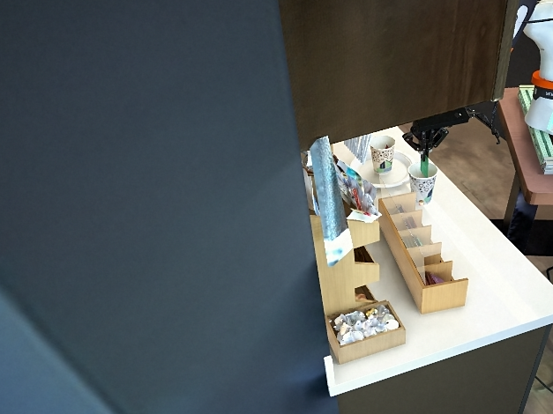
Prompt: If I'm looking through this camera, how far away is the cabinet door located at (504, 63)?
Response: 73.3 cm.

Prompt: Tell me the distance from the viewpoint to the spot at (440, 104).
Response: 74.6 cm.

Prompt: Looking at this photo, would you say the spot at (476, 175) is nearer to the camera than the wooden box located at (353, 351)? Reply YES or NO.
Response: NO.

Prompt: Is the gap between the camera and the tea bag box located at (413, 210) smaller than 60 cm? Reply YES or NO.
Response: NO.

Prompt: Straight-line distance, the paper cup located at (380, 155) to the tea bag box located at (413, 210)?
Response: 43.2 cm.

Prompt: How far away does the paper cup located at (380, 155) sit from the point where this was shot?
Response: 159.3 cm.

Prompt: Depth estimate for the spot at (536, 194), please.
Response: 139.9 cm.

